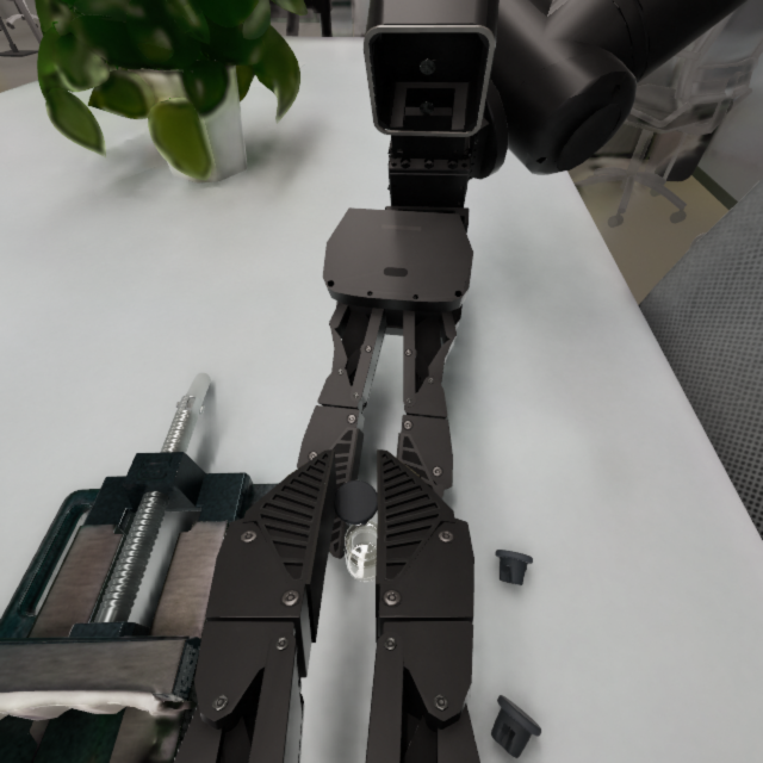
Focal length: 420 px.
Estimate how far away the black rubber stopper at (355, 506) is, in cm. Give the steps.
True size ~ 1.8 cm
Endpoints: (355, 480), (355, 524)
Size in pixels = 524 - 480 = 44 px
Depth = focal length * true size / size in pixels = 420 * 1.8 / 44 = 17.2 cm
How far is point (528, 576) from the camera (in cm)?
22.2
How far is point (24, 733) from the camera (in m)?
0.158
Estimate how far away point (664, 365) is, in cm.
33.2
